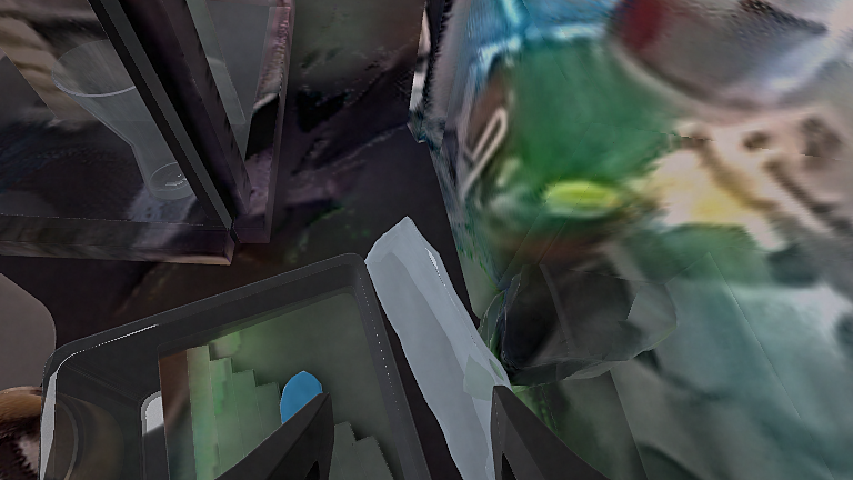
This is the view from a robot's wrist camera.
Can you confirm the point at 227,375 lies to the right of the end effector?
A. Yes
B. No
B. No
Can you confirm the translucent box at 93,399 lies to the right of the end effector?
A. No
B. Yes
A. No
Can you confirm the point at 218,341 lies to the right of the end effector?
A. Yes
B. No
B. No
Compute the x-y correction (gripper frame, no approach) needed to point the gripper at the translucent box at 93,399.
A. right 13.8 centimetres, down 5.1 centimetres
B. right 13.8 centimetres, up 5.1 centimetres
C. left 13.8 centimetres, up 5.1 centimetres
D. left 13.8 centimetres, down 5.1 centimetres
D. left 13.8 centimetres, down 5.1 centimetres
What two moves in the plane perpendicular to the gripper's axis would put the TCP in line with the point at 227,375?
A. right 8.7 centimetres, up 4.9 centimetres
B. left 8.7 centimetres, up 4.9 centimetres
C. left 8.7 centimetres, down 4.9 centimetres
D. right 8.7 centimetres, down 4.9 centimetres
C. left 8.7 centimetres, down 4.9 centimetres
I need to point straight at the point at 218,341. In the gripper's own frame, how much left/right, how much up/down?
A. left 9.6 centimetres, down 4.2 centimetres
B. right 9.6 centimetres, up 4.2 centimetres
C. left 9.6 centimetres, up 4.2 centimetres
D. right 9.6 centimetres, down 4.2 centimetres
A. left 9.6 centimetres, down 4.2 centimetres
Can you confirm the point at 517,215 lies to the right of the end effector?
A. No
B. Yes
B. Yes
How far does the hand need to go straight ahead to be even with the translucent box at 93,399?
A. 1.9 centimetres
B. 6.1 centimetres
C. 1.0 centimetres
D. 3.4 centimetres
B. 6.1 centimetres
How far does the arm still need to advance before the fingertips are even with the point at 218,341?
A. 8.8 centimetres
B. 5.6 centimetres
A. 8.8 centimetres
